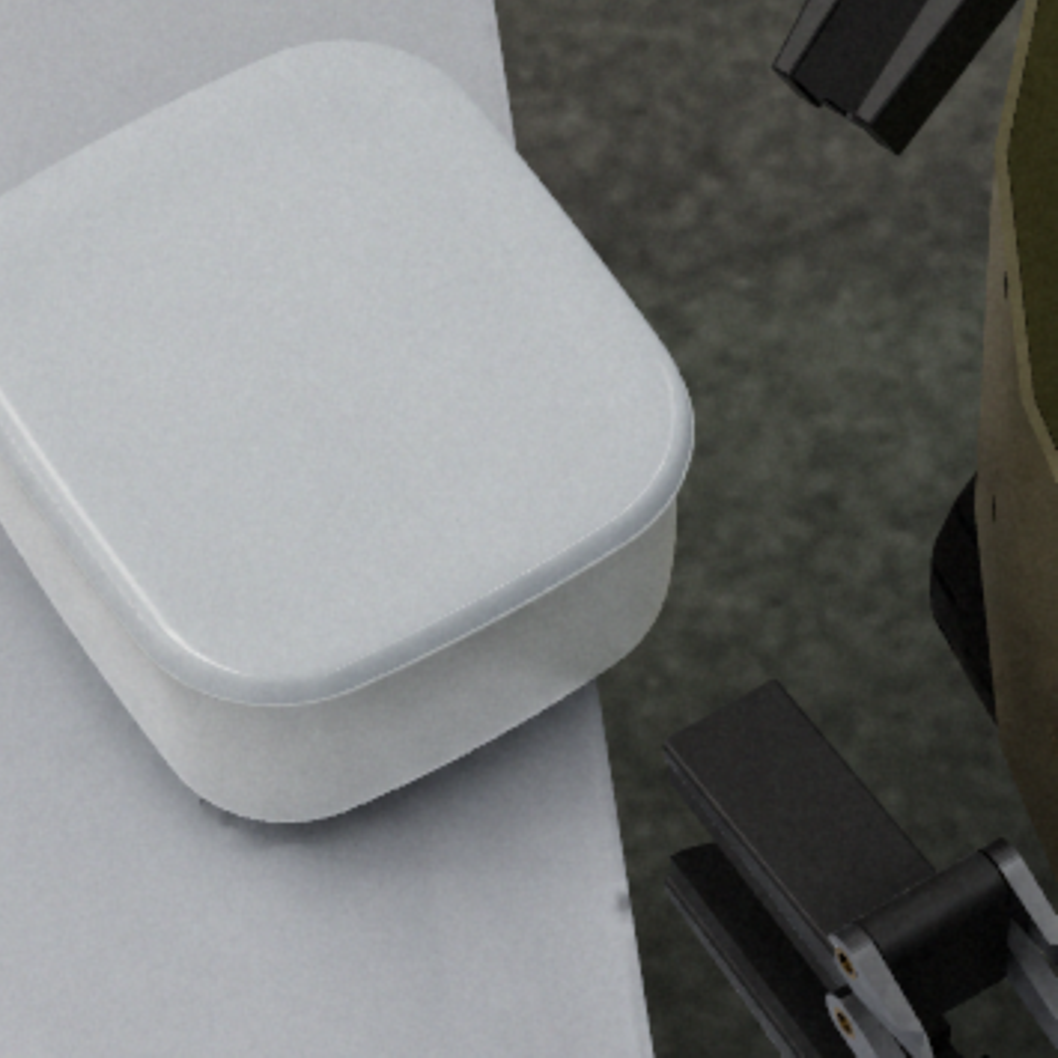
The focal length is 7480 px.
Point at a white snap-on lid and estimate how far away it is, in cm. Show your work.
Location: (284, 281)
Edges: (60, 541), (558, 205)
Apparent size = √((558 − 60)² + (541 − 205)²) = 601 px
Physical size ≈ 11.5 cm
Depth = focal length × physical size / apparent size = 7480 × 11.5 / 601 = 143.1 cm
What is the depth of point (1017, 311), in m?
1.76
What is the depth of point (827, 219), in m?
2.21
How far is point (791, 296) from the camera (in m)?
2.20
